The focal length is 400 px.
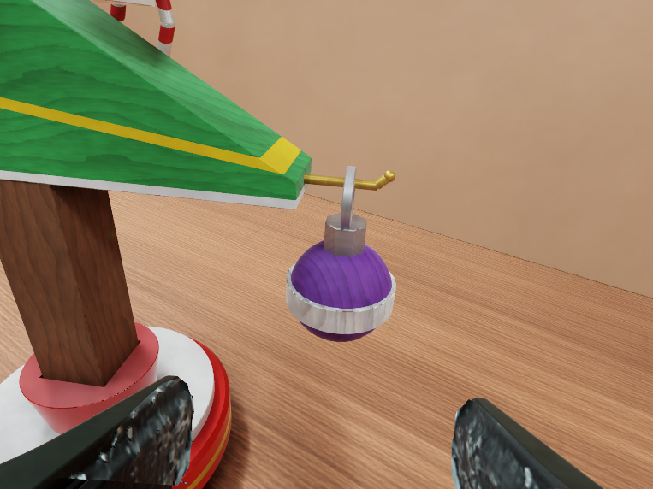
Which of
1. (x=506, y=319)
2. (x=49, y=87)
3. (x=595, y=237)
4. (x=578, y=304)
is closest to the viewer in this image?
(x=49, y=87)

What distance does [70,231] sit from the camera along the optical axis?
13.2cm

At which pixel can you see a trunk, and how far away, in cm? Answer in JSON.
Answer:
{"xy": [74, 340], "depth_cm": 15.0}

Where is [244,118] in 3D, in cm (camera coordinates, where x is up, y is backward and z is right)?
(3.9, -12.4, -2.5)

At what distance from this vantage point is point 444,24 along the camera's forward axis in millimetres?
354

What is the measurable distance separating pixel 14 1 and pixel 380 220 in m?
0.38

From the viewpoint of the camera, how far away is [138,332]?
0.19m

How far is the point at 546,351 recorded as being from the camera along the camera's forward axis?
10.69 inches

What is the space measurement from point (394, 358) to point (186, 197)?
0.18m

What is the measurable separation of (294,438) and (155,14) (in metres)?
0.57

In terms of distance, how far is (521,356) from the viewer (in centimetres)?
26.5

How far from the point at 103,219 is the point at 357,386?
0.16m

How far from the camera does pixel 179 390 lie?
9.0cm

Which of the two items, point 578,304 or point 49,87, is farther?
point 578,304

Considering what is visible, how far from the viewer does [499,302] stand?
12.61 inches

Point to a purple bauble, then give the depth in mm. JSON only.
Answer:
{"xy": [348, 300], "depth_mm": 123}

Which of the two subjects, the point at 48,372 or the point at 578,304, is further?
the point at 578,304

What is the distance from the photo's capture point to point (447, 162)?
395 millimetres

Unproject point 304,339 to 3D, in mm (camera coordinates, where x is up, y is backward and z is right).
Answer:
(-63, -268, -15)
